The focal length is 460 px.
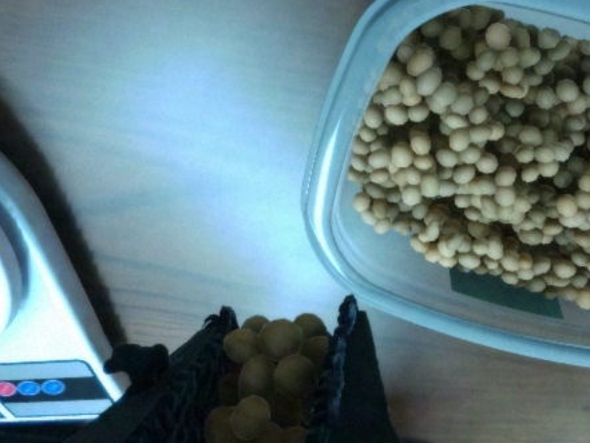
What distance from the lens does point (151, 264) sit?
0.878 ft

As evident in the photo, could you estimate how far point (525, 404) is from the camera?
0.288 metres

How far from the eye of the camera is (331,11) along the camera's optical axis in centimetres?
17.7

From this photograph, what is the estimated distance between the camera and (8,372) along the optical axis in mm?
299

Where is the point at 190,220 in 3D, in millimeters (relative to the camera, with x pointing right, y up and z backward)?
(-47, 3, -247)

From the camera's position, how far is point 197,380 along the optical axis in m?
0.077

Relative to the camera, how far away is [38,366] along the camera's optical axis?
292 millimetres

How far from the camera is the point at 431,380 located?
0.945 feet

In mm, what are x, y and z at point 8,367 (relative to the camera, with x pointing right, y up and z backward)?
(-149, -76, -295)

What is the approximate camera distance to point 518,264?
0.164 m

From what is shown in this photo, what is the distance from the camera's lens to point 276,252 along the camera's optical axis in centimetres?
25.0
